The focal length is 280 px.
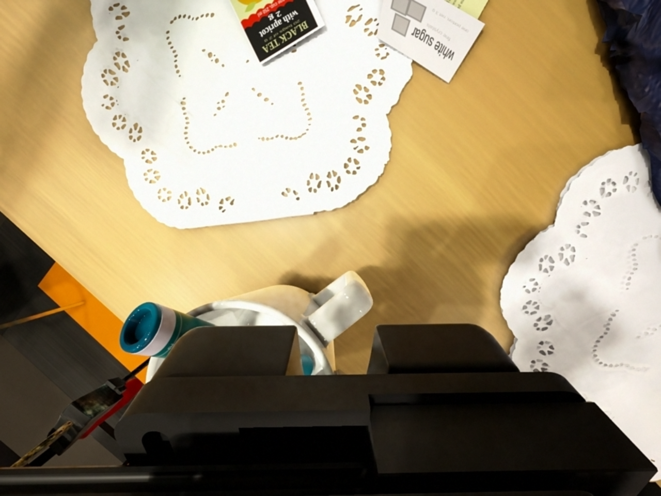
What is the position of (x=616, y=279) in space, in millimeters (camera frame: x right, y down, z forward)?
(204, 22, 197)

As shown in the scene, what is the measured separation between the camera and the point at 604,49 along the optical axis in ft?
0.593

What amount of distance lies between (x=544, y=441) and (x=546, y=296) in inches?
8.54

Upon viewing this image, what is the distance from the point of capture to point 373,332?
0.222 meters

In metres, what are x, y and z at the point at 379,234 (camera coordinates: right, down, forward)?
(0.037, -0.010, 0.211)

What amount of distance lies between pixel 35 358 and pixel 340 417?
171.8 centimetres

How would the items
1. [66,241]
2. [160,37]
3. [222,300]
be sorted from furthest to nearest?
[66,241], [160,37], [222,300]

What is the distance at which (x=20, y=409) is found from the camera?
3.910 feet

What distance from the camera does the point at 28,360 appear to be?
115.4cm

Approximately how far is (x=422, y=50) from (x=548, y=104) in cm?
9.4

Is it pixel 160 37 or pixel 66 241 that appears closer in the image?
pixel 160 37

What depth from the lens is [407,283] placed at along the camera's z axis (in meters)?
0.214

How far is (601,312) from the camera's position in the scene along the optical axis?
0.660ft

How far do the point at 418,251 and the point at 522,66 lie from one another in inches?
5.60

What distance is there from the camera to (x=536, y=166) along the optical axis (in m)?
0.194

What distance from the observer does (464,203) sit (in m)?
0.202

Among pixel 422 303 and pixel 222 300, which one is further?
pixel 422 303

